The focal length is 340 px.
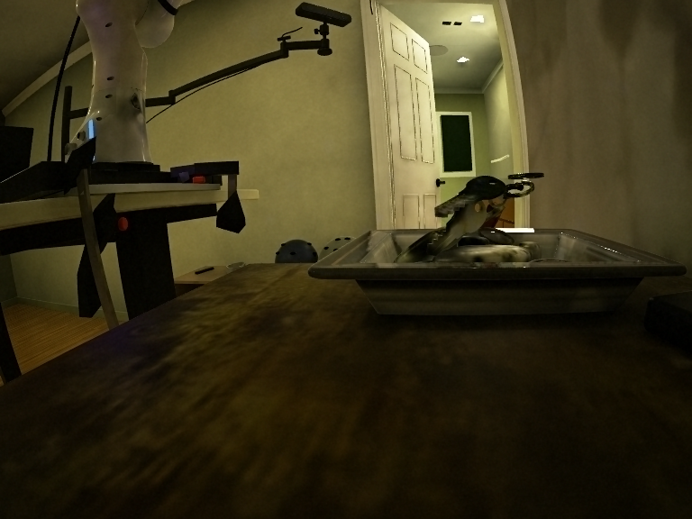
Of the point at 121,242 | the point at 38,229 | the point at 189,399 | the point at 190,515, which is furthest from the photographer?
the point at 121,242

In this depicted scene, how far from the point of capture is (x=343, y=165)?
1.728 meters

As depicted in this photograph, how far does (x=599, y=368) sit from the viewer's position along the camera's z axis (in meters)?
0.079

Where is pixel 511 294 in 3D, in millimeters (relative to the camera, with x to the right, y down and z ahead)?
(68, 14, 126)

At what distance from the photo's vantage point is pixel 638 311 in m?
0.114

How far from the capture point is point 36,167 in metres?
0.268

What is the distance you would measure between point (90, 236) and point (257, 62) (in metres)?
0.764

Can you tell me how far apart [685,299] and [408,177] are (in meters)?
1.938

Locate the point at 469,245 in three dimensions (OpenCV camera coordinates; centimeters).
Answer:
(7.8, -0.9, 20.0)

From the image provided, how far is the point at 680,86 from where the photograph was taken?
0.129 metres

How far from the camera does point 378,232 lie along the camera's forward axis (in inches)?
9.65

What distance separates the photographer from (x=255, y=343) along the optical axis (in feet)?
0.398

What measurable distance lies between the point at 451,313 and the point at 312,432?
0.287 feet

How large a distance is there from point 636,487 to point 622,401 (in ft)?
0.106

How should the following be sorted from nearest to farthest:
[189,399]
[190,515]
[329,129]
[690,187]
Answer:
[190,515], [189,399], [690,187], [329,129]

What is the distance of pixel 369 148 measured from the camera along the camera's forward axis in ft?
5.532

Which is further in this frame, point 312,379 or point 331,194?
point 331,194

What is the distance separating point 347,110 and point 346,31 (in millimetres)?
490

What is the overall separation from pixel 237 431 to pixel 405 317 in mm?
90

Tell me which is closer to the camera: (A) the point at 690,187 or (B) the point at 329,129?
(A) the point at 690,187

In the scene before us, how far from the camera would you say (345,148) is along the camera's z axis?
5.606 feet

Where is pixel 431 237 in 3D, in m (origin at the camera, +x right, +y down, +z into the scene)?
(0.047, -0.012, 0.183)
